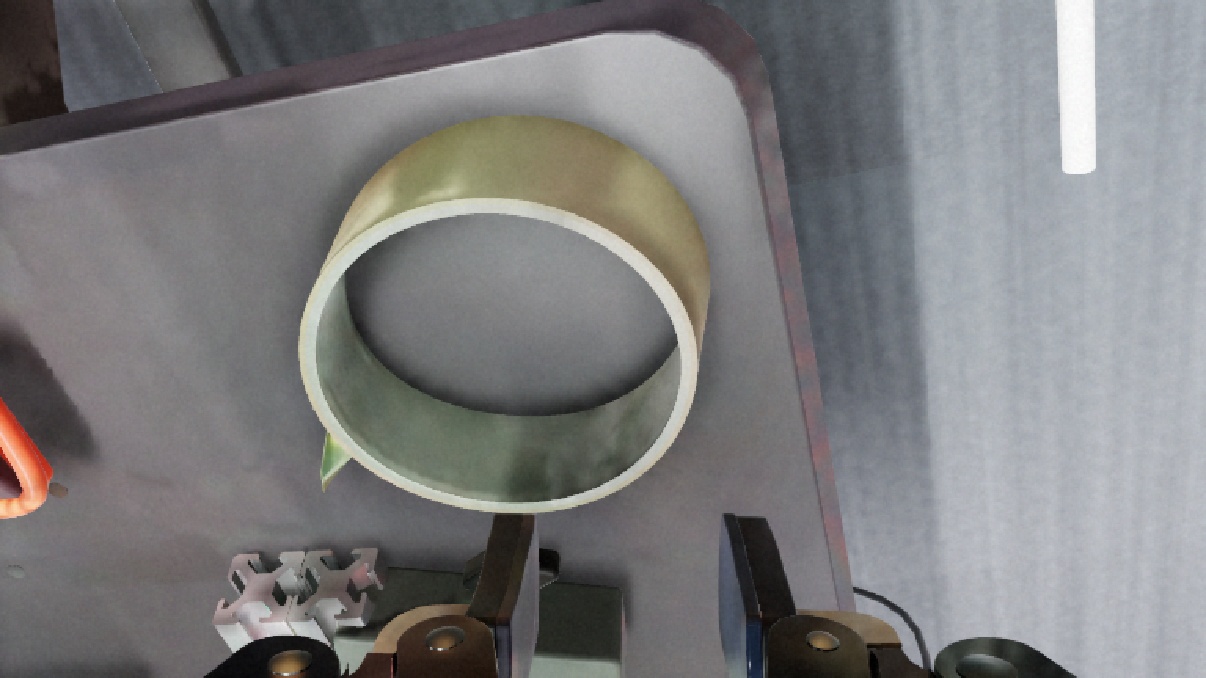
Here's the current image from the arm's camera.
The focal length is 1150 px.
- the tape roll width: 7.7cm.
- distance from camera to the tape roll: 21.8cm.
